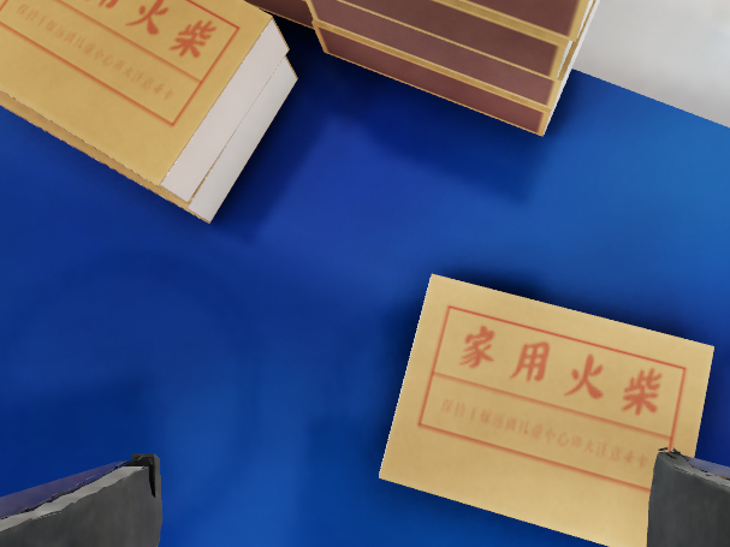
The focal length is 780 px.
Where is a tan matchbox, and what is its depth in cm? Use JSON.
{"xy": [517, 439], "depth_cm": 13.2}
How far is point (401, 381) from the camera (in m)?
0.151
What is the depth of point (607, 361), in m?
0.134
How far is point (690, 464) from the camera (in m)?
0.083
